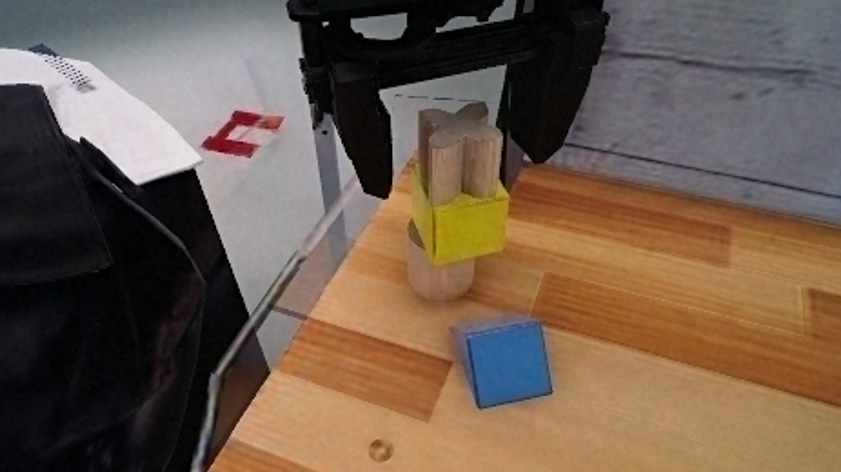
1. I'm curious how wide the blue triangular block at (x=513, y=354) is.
31 millimetres
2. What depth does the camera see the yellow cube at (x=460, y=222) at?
219 millimetres
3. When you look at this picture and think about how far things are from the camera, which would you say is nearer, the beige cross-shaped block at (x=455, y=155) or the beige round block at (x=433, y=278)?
the beige cross-shaped block
